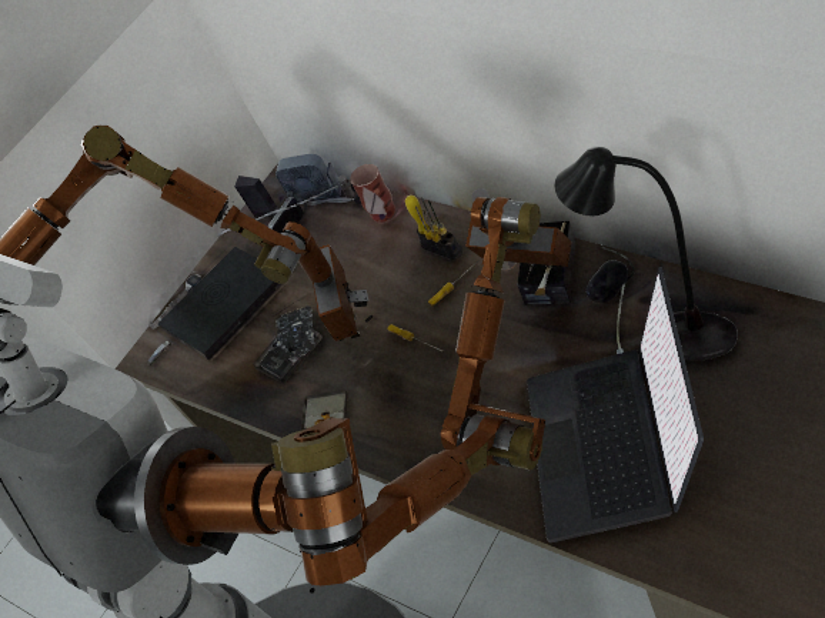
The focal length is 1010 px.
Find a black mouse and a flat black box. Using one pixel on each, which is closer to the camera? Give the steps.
Black mouse: at (603, 286), depth ≈ 183.3 cm
Flat black box: at (240, 297), depth ≈ 208.8 cm
Comparison: 183.3 < 208.8
Closer to the camera: black mouse
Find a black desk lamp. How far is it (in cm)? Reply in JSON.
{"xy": [597, 170], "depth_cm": 144.6}
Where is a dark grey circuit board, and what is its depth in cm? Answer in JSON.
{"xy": [303, 316], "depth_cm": 201.2}
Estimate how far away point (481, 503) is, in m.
1.68
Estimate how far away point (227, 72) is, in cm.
215.7
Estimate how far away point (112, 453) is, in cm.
120.0
